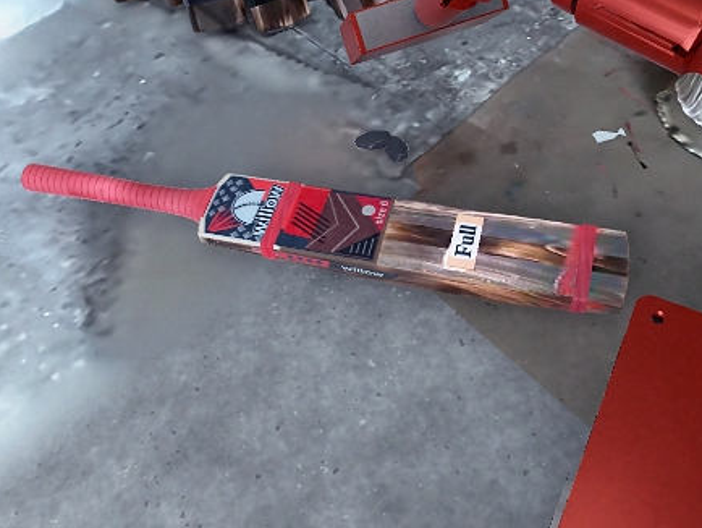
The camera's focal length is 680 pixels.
Is it the cricket bat at x=380, y=229 or point x=634, y=464 that's farther from the camera? the cricket bat at x=380, y=229
What's the camera depth reading for point x=641, y=340? approx. 545 millimetres
Does point x=502, y=253 or point x=615, y=413 sit farther from the camera? point x=502, y=253
Estimate the distance between the camera and point x=634, y=34. approx. 483 millimetres
Point x=83, y=174 and point x=291, y=17: which one is nearer to the camera? point x=83, y=174
